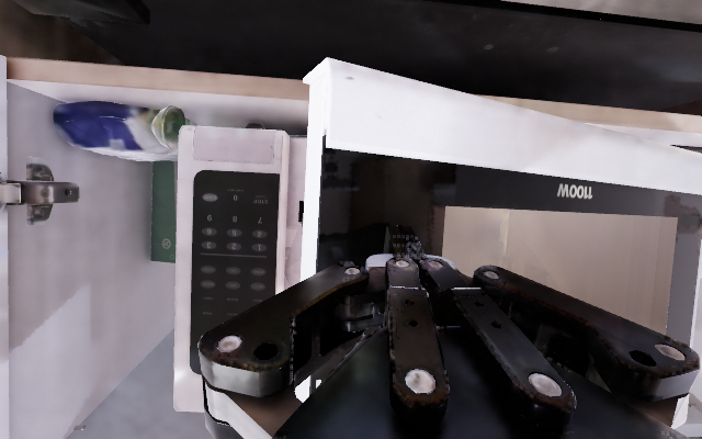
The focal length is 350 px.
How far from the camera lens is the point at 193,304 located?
1.082 ft

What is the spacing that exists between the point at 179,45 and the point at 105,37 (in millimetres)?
69

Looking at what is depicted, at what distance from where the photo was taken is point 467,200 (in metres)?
0.20

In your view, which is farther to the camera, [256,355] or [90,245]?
[90,245]

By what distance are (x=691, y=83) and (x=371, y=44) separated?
0.39 metres

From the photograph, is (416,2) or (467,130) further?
(416,2)

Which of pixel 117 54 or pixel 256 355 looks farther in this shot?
pixel 117 54

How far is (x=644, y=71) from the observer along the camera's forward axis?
380 millimetres

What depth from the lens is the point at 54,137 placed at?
32.5 centimetres

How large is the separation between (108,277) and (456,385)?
47.2 cm

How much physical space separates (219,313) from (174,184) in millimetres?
262

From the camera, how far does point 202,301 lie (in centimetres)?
33.0

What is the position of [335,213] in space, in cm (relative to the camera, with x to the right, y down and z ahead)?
(-0.7, -0.3, 15.9)

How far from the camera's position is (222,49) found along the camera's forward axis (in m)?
0.36

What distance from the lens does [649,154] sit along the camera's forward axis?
0.28m

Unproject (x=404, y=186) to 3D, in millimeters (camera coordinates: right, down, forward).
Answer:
(27, -17, 175)

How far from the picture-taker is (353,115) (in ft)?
0.51

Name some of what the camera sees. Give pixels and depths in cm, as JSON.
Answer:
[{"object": "small green cup", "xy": [169, 136], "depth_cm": 35.2}]
